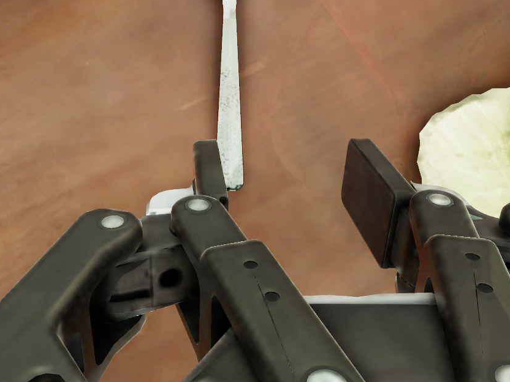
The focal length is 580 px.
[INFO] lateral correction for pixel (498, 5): 0.116 meters to the right.
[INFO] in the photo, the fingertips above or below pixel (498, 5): Below.
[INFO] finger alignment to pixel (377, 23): 0.059 meters to the right / 0.022 meters up.
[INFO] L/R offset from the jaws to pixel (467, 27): 0.100 meters to the right.
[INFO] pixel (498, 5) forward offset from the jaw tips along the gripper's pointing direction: 0.100 meters.
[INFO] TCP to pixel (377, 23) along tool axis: 0.093 meters.
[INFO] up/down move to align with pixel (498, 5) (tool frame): 0.028 meters up.
